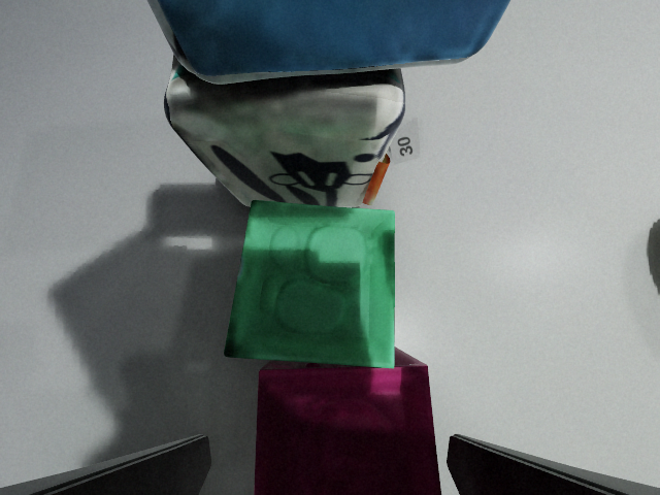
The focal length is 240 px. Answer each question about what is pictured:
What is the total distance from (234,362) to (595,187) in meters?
0.239

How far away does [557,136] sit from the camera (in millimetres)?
159

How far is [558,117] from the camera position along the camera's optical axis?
0.163 meters

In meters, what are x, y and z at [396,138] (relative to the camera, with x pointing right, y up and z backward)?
(0.043, 0.071, -0.155)

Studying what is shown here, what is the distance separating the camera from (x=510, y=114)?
0.535 feet

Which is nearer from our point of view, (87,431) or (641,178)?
(87,431)

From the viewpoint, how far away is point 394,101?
0.072m

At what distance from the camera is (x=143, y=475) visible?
49 mm

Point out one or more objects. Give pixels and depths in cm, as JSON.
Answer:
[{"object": "green block", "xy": [293, 291], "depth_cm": 8.1}]

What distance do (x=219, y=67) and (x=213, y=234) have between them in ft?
0.332

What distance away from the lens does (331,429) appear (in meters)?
0.073

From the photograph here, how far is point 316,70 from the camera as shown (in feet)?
0.205

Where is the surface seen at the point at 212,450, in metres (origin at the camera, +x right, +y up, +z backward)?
(-0.057, -0.098, -0.115)

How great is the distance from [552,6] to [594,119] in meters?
0.106

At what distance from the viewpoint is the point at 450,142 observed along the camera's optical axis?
6.20 inches

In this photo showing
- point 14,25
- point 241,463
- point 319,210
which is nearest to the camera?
point 319,210

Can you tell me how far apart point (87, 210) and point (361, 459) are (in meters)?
0.194

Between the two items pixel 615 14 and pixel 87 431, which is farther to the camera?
pixel 615 14
